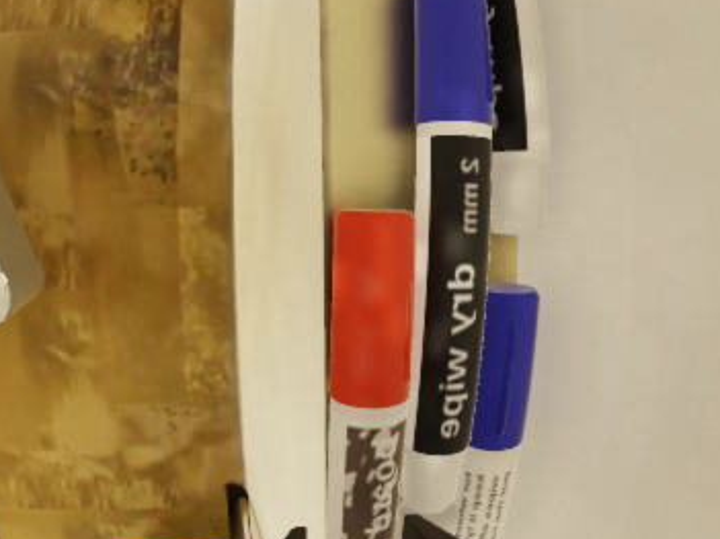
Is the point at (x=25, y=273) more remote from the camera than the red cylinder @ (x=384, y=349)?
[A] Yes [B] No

A

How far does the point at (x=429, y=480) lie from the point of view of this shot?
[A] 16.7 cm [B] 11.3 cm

B

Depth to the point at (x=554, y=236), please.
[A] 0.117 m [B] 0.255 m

A

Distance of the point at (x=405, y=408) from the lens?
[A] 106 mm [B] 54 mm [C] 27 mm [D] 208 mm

A

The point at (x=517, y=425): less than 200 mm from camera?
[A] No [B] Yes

B

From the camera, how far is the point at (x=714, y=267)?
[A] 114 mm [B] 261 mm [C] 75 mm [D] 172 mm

C

